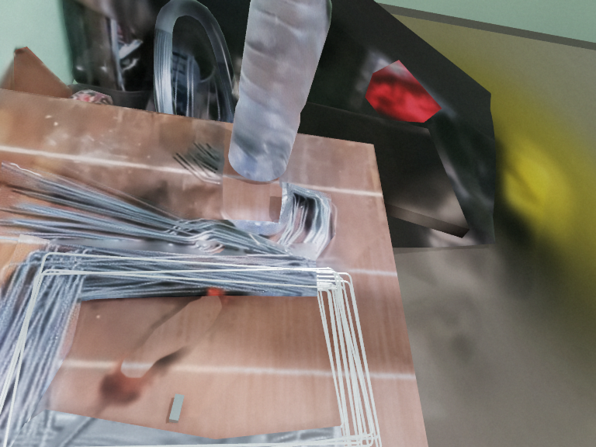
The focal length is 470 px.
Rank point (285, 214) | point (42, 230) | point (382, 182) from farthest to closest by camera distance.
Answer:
point (382, 182), point (285, 214), point (42, 230)

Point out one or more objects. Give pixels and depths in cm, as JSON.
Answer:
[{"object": "water bottle", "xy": [268, 148], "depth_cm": 49.0}, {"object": "small grey block", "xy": [174, 413], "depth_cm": 35.9}]

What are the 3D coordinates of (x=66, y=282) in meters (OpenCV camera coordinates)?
(-0.201, 0.051, 0.405)

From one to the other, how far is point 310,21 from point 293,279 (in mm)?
235

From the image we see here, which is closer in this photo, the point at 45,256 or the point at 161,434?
the point at 161,434

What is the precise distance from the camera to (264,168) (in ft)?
1.684

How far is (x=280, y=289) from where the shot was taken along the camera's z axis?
17.77 inches

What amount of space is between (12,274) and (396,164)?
77.4 centimetres

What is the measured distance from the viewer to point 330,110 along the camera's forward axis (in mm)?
1064

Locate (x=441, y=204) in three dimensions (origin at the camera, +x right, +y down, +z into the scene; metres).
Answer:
(0.293, -0.039, 0.957)

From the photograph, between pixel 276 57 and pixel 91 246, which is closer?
pixel 276 57

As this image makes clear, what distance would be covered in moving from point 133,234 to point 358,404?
26.1 centimetres

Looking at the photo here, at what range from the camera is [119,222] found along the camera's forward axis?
0.459 m

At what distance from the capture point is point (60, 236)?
0.426m

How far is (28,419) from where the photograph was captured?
33.8 centimetres

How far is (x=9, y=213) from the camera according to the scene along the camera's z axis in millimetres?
439

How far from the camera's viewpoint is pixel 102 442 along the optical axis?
1.109 ft
